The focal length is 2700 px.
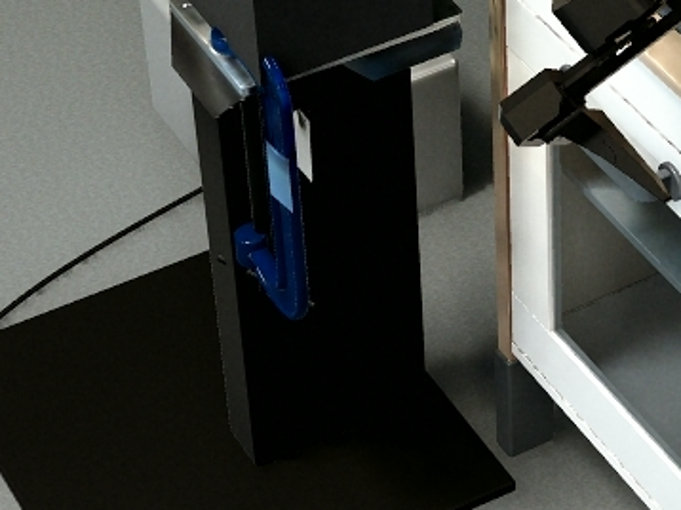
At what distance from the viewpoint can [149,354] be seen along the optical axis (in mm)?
2396

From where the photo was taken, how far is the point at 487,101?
2.656 metres

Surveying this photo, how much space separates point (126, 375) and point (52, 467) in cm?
12.1

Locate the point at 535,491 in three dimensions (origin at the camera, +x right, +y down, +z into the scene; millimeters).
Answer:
(163, 199, 2263)

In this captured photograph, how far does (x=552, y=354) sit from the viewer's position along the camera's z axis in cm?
213.7

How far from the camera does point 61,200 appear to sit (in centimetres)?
257.9

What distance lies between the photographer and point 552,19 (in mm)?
1914

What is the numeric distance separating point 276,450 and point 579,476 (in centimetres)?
25.6

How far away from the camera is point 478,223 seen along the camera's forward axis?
2.521 meters

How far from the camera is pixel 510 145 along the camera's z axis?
2.061 meters

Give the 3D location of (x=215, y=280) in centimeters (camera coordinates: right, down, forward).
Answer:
(-10.1, 2.1, 219.4)

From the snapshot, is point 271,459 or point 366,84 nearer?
point 366,84

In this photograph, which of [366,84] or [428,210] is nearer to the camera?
[366,84]

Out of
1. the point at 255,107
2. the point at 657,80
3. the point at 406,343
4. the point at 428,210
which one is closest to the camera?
the point at 657,80

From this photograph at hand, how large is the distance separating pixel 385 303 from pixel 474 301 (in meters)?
0.221

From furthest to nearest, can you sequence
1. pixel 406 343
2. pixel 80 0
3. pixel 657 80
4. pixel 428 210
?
1. pixel 80 0
2. pixel 428 210
3. pixel 406 343
4. pixel 657 80

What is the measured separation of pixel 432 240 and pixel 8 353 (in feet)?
1.332

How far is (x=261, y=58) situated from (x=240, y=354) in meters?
0.376

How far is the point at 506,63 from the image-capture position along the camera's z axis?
201.5 cm

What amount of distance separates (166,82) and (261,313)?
0.484 m

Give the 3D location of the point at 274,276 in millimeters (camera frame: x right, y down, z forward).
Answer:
(-50, 17, 2065)

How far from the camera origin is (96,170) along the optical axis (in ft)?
8.564
